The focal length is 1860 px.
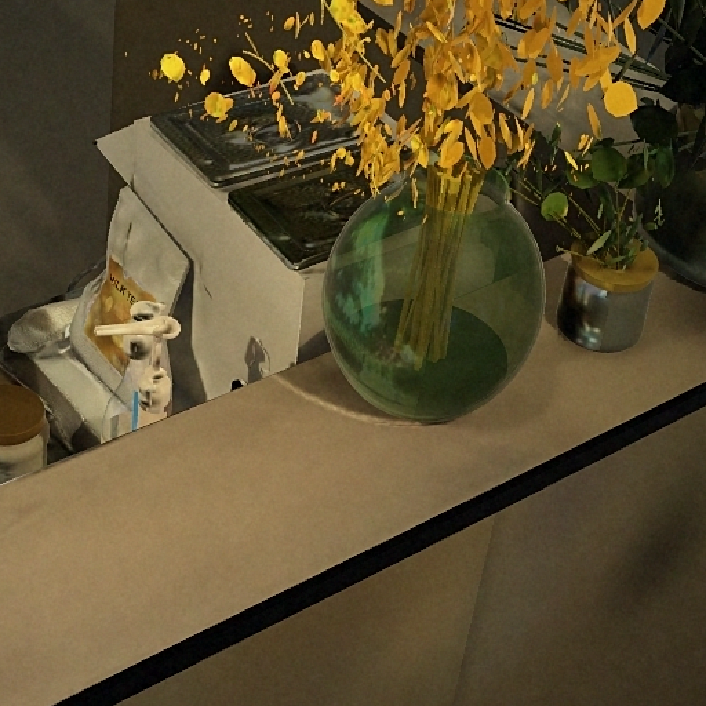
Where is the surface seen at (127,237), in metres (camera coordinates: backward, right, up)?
(-2.272, -0.276, 0.141)

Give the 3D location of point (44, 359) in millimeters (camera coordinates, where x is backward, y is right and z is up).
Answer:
(-2392, -397, -8)

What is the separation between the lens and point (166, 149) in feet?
7.220

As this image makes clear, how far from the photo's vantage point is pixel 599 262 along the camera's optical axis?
2088mm

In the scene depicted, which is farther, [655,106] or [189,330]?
[189,330]

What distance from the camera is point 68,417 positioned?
2.350 m

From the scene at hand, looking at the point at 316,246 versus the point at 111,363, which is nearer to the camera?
the point at 316,246

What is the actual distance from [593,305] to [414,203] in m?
0.346

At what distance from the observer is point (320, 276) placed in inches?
80.52

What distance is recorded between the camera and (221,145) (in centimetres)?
220.7

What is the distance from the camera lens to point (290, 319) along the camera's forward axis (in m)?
2.088

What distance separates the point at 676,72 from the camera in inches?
82.91

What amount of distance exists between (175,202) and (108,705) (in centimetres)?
73.7

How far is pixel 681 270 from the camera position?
2.243 meters

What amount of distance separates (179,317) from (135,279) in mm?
82

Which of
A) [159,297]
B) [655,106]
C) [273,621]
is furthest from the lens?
[159,297]

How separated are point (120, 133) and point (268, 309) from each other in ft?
1.130
